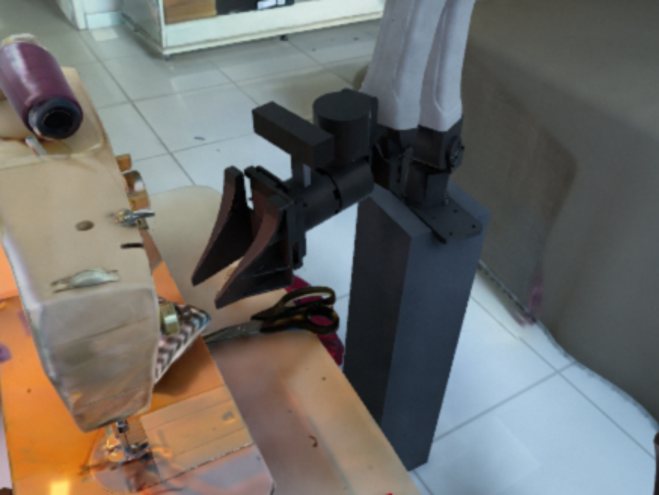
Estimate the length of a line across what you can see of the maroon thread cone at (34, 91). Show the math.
Physical size ≈ 4.8 cm
Opposite edges: (12, 105), (63, 75)
Size in the image = √((63 - 12)² + (105 - 75)²) = 59 px
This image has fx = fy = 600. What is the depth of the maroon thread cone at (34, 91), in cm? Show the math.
Distance from the camera = focal length · physical size / size in the image = 600 · 4.8 / 59 = 48.8 cm
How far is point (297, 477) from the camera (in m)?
0.534
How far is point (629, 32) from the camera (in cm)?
156.6
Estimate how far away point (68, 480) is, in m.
0.461
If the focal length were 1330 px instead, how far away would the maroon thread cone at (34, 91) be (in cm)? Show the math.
Distance from the camera = focal length · physical size / size in the image = 1330 · 4.8 / 59 = 108.2 cm
